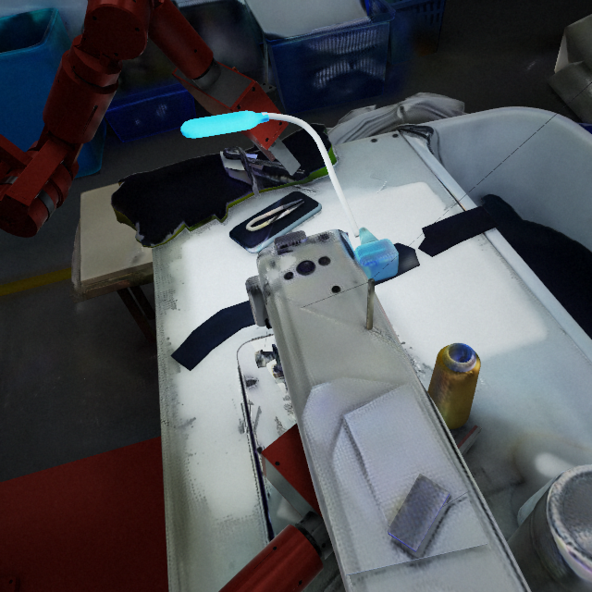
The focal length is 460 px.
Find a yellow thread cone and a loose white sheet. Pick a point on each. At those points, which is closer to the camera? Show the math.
Yellow thread cone: at (454, 384), depth ≈ 43.2 cm
Loose white sheet: at (399, 437), depth ≈ 27.6 cm
Compare the depths: 27.6 < 43.2
Closer to the camera: loose white sheet
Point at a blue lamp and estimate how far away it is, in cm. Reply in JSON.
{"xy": [379, 253], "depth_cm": 39.7}
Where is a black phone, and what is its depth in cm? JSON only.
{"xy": [292, 219], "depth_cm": 75.0}
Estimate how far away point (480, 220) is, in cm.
70.0
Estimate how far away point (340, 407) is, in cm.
29.7
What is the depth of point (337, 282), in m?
0.374
